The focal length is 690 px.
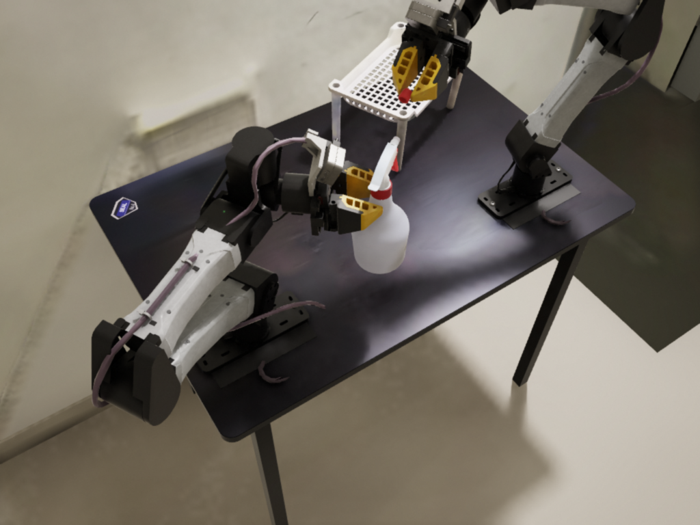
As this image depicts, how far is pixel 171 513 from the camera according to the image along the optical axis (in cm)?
167.7

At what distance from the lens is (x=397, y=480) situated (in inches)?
68.31

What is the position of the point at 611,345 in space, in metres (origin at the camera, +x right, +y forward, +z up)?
(0.758, 1.992, -0.241)

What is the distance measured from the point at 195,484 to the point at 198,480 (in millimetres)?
10

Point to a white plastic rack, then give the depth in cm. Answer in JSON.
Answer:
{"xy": [344, 84], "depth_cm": 137.9}

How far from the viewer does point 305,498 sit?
1.703 meters

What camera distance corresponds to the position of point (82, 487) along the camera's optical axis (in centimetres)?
171.5

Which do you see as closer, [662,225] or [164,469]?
[164,469]

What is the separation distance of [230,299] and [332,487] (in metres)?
0.889

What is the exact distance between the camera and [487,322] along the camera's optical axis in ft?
6.686

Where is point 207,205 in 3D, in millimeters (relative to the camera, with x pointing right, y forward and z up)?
(-199, 961, 80)

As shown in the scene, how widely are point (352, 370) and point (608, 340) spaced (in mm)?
1162

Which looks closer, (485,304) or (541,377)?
(541,377)

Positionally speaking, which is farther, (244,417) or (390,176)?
(390,176)

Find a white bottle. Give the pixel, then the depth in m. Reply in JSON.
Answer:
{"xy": [383, 237], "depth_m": 0.996}

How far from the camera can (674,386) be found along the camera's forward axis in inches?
75.22

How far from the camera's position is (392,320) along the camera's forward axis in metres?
1.177

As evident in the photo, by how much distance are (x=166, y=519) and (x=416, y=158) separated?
1049 mm

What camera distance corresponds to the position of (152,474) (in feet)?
5.698
